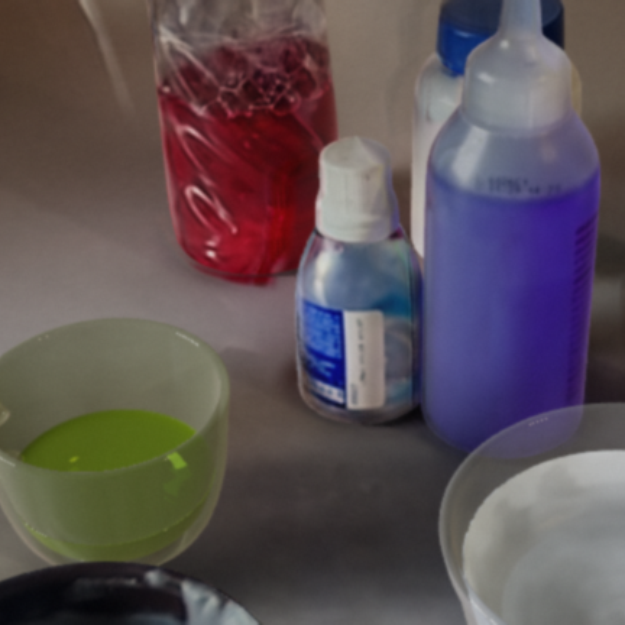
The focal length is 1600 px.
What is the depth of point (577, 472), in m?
0.365
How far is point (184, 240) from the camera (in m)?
0.555
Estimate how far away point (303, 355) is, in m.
0.480
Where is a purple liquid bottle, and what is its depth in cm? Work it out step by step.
Pixel: (478, 203)
Endpoints: (424, 277), (593, 281)
Size in the image = sqrt((593 - 424)^2 + (281 - 277)^2) = 169 px
Real size ≈ 4.7 cm
Distance from the camera = focal length * real size / size in the image = 1600 * 4.7 / 169 = 44.5 cm
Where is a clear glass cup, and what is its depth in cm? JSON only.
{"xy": [51, 424], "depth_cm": 44.8}
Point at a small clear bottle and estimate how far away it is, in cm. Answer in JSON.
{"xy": [360, 343], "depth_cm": 46.4}
